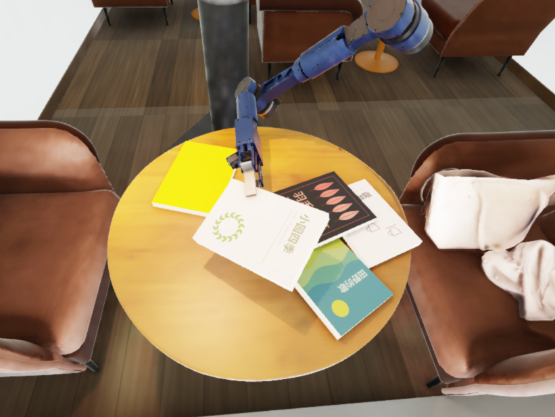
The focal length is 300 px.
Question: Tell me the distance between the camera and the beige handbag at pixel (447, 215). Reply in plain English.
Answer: Relative to the camera, the beige handbag at pixel (447, 215) sits at a depth of 107.8 cm.

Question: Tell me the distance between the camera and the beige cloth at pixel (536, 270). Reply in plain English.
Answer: Relative to the camera, the beige cloth at pixel (536, 270) sits at a depth of 98.9 cm.

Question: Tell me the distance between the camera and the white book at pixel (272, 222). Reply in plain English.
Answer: Relative to the camera, the white book at pixel (272, 222) sits at a depth of 56.2 cm.

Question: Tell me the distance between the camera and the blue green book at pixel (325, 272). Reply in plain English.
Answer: Relative to the camera, the blue green book at pixel (325, 272) sits at a depth of 63.0 cm.

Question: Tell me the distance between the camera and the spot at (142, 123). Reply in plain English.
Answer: Relative to the camera, the spot at (142, 123) sits at a depth of 207.2 cm.

